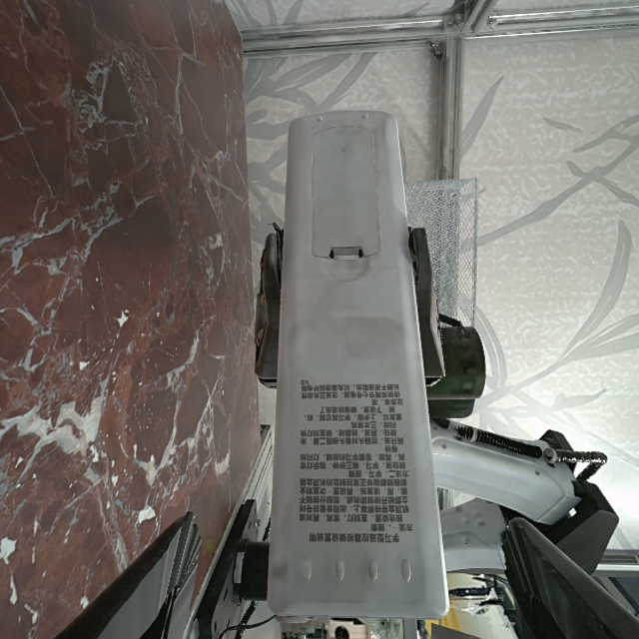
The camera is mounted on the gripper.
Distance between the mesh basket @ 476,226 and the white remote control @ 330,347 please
Approximately 53.5 centimetres
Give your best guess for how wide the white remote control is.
Approximately 4.7 centimetres
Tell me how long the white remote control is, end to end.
Approximately 17.3 centimetres
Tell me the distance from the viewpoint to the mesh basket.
Approximately 57.6 centimetres
